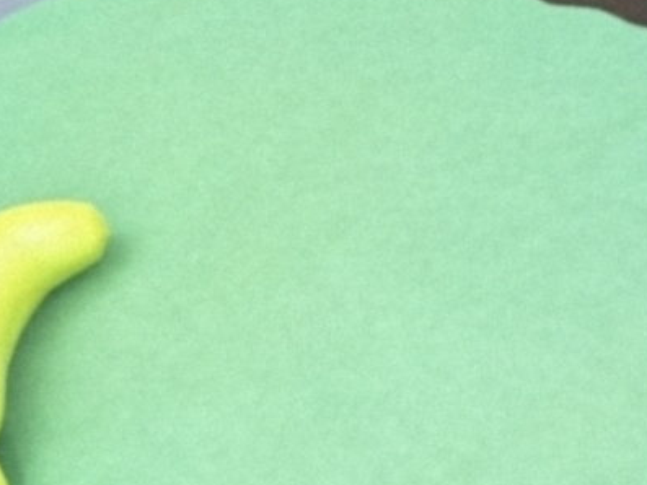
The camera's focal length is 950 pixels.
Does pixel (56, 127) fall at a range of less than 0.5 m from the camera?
yes

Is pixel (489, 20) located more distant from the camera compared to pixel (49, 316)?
yes

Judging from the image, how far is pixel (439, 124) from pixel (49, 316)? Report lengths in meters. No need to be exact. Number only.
0.08

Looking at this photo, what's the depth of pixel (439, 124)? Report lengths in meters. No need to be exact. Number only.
0.19

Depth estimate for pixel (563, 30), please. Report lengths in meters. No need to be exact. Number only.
0.20

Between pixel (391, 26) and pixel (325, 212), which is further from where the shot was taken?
pixel (391, 26)

